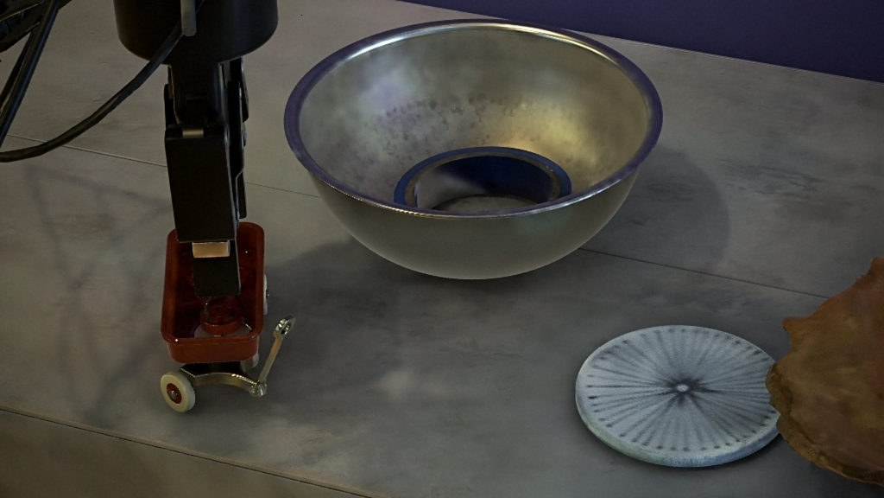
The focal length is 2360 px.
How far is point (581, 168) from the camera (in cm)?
129.3
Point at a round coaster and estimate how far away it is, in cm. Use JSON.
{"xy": [681, 396], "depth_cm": 114.3}
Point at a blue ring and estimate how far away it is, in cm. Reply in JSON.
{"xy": [534, 177], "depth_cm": 128.0}
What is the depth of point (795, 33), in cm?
141.5
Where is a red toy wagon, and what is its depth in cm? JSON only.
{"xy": [217, 367], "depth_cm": 114.9}
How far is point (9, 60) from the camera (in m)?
1.439
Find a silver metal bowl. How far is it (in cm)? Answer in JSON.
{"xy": [539, 105], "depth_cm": 131.6}
